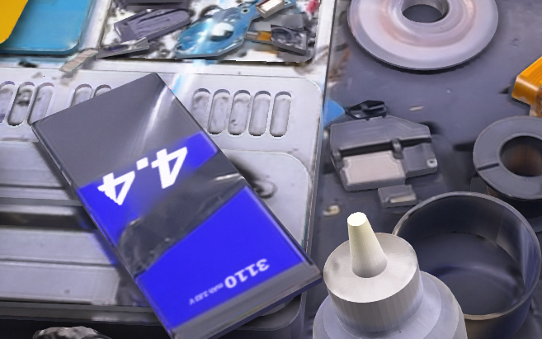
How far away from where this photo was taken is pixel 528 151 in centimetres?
36.8

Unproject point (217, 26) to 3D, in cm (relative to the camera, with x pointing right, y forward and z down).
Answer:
(-1.9, 41.6, -5.0)

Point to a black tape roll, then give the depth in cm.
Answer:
[488,329], 32.8 cm

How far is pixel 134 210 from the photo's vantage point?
1.152ft

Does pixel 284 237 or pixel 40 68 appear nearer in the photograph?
pixel 284 237

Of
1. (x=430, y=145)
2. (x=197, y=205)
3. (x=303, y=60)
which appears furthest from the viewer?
(x=303, y=60)

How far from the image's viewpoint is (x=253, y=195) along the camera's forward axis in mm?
351

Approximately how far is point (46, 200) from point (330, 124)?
97mm

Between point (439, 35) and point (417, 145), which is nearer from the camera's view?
point (417, 145)

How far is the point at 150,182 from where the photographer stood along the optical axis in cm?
35.8

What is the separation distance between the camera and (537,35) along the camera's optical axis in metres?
0.415

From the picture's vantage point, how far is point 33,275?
34.5 cm

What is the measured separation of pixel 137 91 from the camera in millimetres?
383

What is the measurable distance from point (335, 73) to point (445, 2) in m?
0.048

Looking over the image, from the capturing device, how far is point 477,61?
0.409 m

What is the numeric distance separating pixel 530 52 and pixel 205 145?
0.405 feet

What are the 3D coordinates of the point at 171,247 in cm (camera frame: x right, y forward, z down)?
(-2.9, 34.1, 2.2)

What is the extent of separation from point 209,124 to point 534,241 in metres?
0.111

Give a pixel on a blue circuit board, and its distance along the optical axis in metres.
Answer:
[203, 42], 0.411 metres

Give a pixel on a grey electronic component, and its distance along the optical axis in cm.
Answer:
[392,156], 38.0 cm
